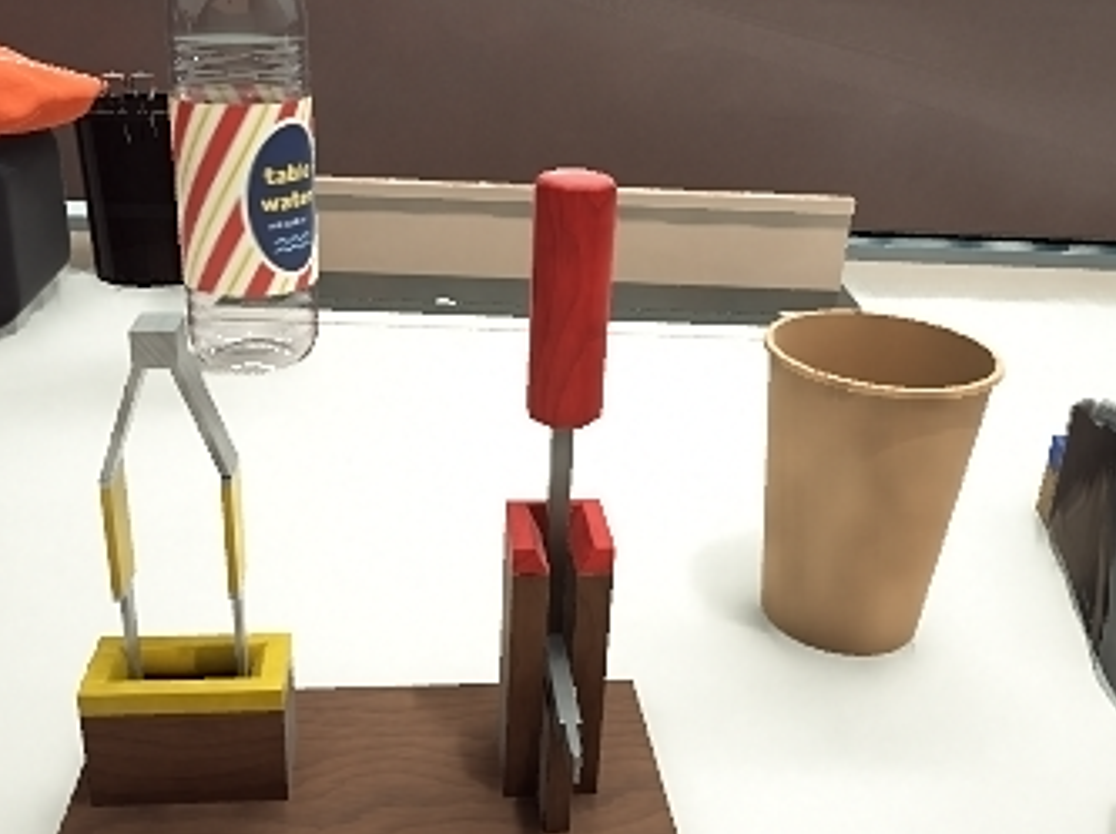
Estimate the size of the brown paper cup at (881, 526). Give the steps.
Real size ~ 11.1 cm
Edge pixels: (880, 656), (885, 312)
Size in the image = sqrt((885 - 880)**2 + (656 - 312)**2) = 344 px
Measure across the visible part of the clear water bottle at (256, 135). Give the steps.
Real size ~ 6.2 cm
Edge pixels: (171, 140), (311, 133)
Size in the image = sqrt((311 - 171)**2 + (140 - 133)**2) = 140 px
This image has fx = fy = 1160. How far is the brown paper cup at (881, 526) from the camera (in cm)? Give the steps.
Distance = focal length * real size / size in the image = 1160 * 11.1 / 344 = 37.4 cm
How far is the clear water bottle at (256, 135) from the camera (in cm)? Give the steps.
Distance = focal length * real size / size in the image = 1160 * 6.2 / 140 = 51.4 cm
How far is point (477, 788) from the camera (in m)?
0.30
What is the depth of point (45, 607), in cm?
37.7
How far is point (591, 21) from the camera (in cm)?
74.4
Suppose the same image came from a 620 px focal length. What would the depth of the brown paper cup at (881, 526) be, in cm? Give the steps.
Distance = focal length * real size / size in the image = 620 * 11.1 / 344 = 20.0 cm
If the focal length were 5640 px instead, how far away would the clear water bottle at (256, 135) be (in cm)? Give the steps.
Distance = focal length * real size / size in the image = 5640 * 6.2 / 140 = 249.8 cm
